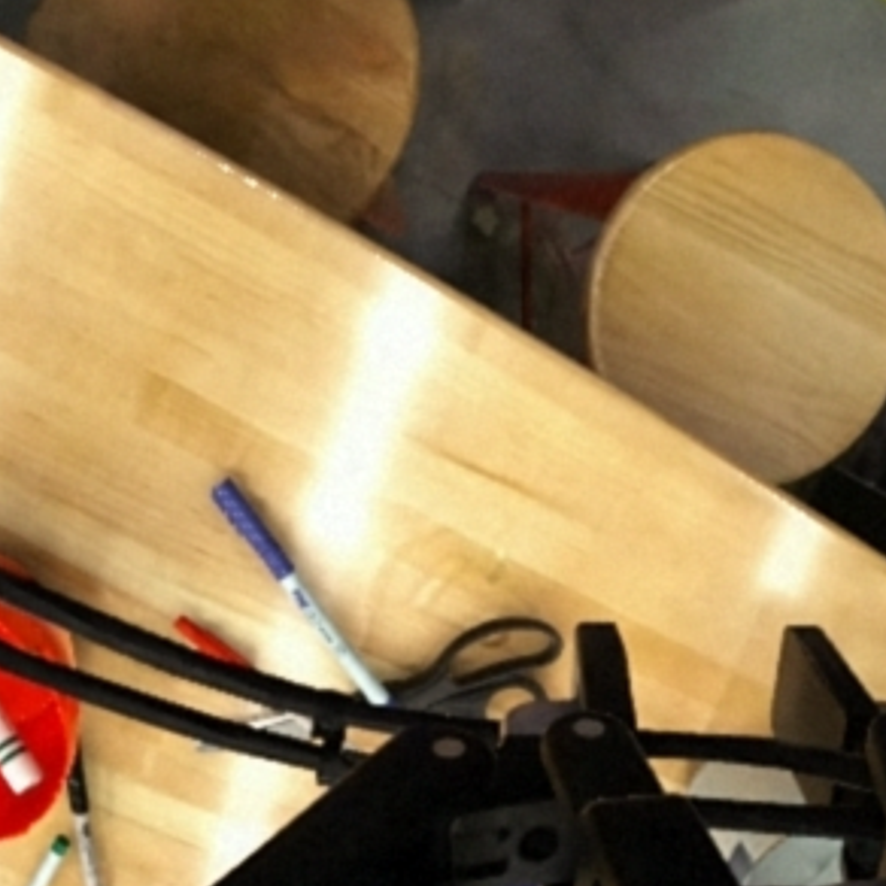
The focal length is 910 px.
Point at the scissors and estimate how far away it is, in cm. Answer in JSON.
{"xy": [483, 684], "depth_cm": 45.7}
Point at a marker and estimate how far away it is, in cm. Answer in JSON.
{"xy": [22, 760], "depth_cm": 35.7}
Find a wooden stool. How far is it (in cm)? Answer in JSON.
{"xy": [781, 271], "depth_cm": 77.9}
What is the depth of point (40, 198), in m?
0.35
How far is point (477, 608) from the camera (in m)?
0.45
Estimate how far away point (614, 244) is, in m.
0.74
